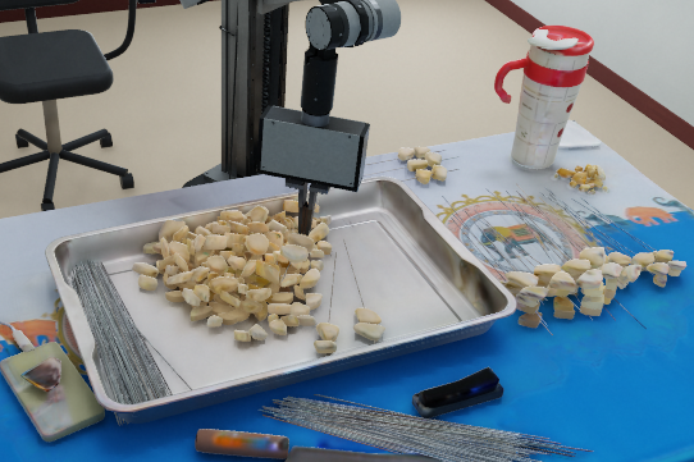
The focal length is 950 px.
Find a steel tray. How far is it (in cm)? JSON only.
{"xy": [412, 275], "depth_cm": 145.4}
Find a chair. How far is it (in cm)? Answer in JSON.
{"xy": [17, 64], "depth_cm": 275.5}
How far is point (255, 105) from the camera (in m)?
2.391
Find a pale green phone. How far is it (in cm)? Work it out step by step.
Location: (73, 405)
Endpoints: (23, 408), (79, 373)
Size in the image = √((79 − 23)² + (408 − 373)²) = 66 px
True size ≈ 8.4 cm
Distance from the camera = focal length × true size ÷ size in the image = 950 × 8.4 ÷ 66 = 120.9 cm
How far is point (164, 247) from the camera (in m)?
1.422
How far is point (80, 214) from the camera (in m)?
1.554
